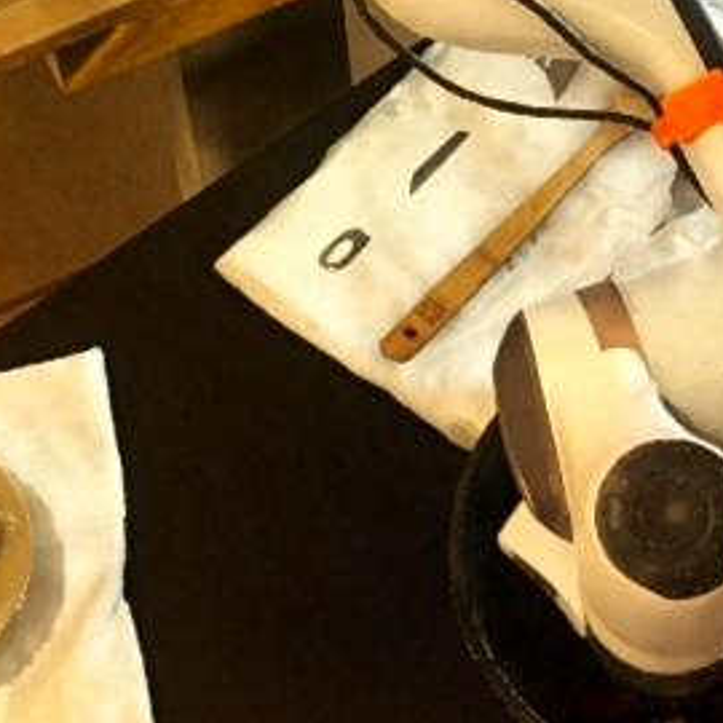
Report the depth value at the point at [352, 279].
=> Approximately 6.8 ft
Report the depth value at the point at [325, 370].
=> Approximately 6.7 ft
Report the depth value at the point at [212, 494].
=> Approximately 6.6 ft
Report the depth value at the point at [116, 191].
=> Approximately 9.6 ft
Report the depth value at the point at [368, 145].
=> Approximately 6.9 ft
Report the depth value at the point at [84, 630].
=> Approximately 6.4 ft
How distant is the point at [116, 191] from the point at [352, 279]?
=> Approximately 2.9 ft
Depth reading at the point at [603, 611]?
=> Approximately 5.1 ft
